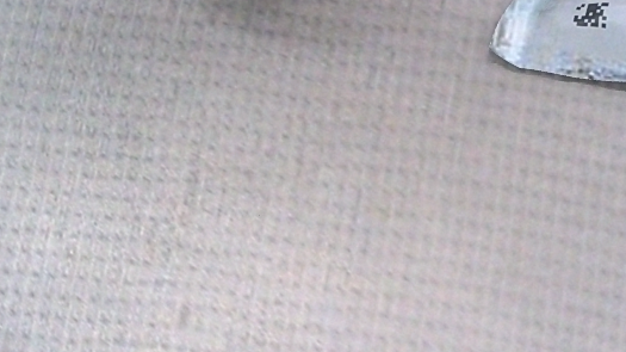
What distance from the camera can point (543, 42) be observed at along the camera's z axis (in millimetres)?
1961

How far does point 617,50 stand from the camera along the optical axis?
6.402 ft

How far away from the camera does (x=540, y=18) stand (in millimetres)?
1966

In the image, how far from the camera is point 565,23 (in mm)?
1960
